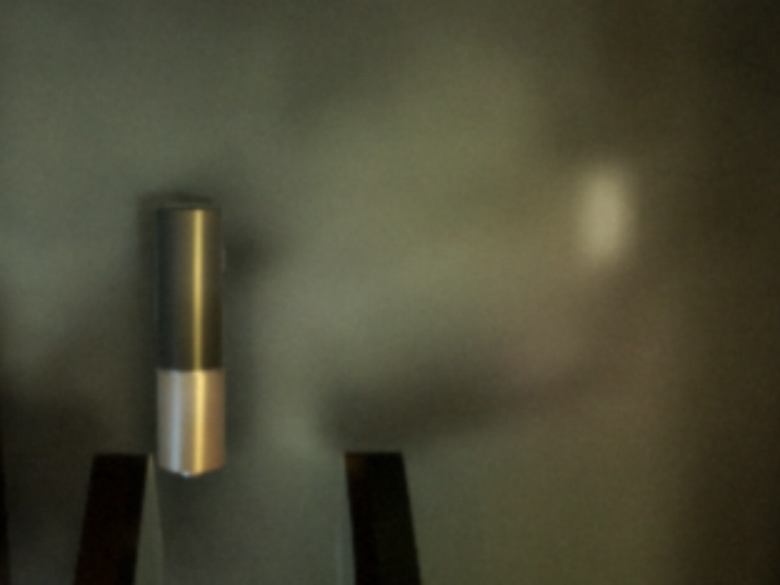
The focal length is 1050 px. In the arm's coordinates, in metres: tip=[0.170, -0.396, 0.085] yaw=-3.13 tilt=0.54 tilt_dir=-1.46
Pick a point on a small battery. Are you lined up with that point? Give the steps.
Small battery: pixel (198, 413)
Spot straight below the gripper: (266, 396)
Error right in the image ≈ -0.010 m
Error up in the image ≈ 0.000 m
Image right, in the arm's axes = (cos(yaw), sin(yaw)) = (cos(-3.13), sin(-3.13)) = (-1.000, -0.012)
Image up, in the arm's axes = (-sin(yaw), cos(yaw)) = (0.012, -1.000)
Move = error right * image right + error up * image up = -0.010 * (-1.000, -0.012) + 0.000 * (0.012, -1.000) = (0.010, 0.000) m
Goal = tip + move = (0.170, -0.396) + (0.010, 0.000) = (0.180, -0.396) m
Distance to move = sqrt(0.010^2 + 0.000^2) = 0.010 m
Lined up (within 0.02 m)? 0.010 < 0.02, so yes
